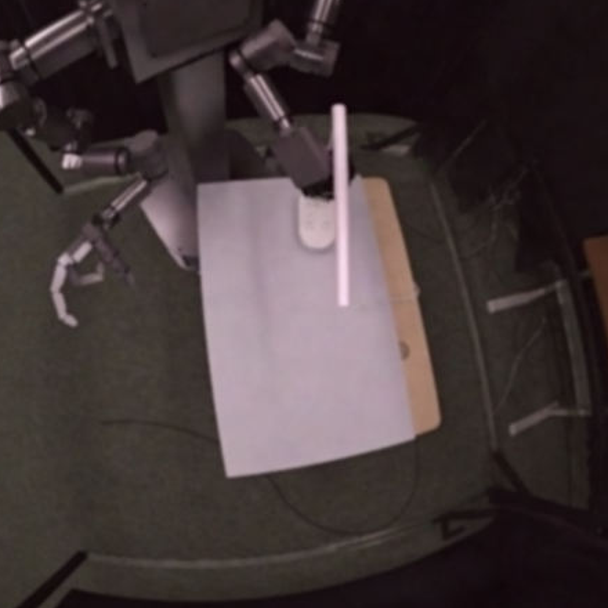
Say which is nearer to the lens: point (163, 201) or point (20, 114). point (20, 114)
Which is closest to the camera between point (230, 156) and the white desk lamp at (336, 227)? the white desk lamp at (336, 227)
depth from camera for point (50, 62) 0.353 meters
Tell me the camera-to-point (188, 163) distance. 0.918 meters
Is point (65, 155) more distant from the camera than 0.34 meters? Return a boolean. true
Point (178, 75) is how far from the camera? 0.573 meters
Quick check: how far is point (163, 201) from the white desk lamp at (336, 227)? 0.883 meters
